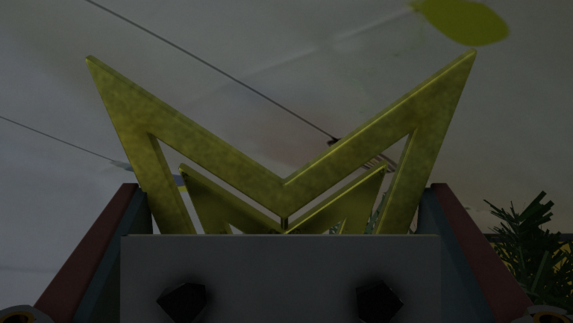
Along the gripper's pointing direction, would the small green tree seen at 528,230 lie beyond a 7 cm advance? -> yep
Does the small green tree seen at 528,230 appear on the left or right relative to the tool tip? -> right
